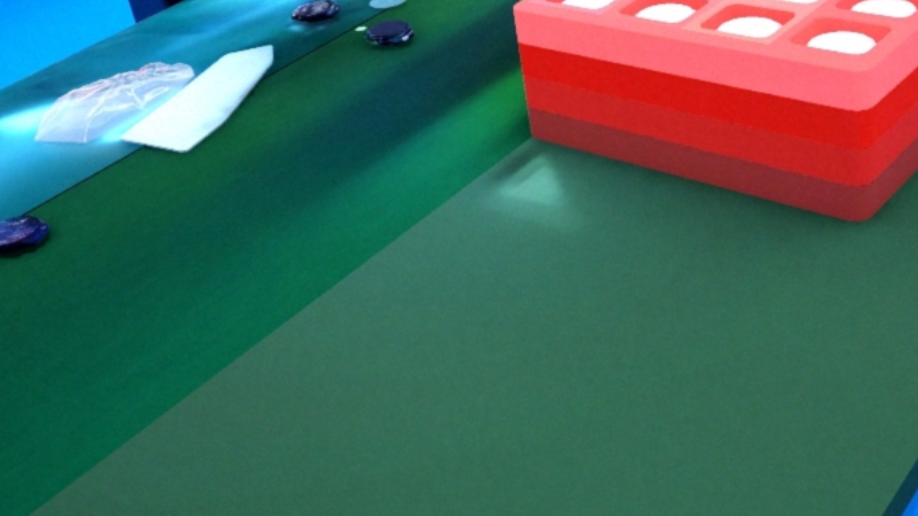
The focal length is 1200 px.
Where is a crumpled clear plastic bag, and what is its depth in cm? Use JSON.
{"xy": [85, 105], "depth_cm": 117.4}
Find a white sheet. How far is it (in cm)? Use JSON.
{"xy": [174, 126], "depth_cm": 114.1}
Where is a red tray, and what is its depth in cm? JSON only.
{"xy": [740, 169], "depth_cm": 88.9}
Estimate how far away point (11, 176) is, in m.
1.107
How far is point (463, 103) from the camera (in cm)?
110.5
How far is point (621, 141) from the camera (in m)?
0.957
